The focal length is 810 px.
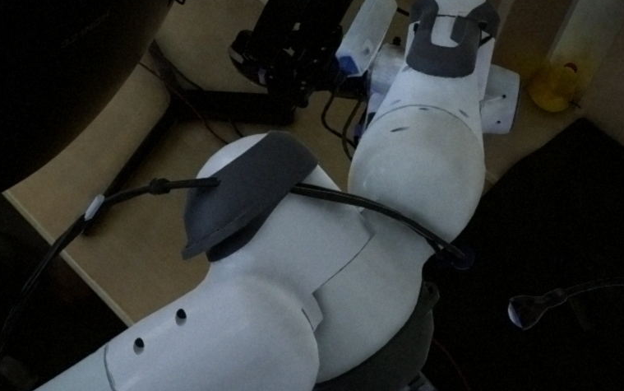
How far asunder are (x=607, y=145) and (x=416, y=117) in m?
0.839

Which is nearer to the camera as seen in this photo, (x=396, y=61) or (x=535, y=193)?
(x=396, y=61)

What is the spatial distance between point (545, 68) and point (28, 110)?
0.875 meters

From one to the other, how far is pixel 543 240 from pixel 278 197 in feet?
2.609

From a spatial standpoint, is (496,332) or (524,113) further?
(524,113)

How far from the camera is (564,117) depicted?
139.8cm

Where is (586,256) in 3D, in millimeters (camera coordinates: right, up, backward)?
(415, -92, -1214)

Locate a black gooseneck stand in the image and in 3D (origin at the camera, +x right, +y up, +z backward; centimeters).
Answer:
[524, 306], at (19.3, -10.1, -73.3)

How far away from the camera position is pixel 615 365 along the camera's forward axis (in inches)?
44.10

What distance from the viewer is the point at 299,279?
1.764 ft

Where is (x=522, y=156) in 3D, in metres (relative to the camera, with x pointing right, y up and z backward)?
(0.345, 0.063, -1.325)

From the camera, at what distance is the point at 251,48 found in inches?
42.92

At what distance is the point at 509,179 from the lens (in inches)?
50.31

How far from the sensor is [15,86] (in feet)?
2.882

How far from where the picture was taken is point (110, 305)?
3.609ft

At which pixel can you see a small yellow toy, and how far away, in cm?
(552, 99), 137.2 cm

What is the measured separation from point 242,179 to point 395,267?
129mm

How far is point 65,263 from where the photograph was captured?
5.803ft

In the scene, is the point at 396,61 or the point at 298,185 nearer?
the point at 298,185
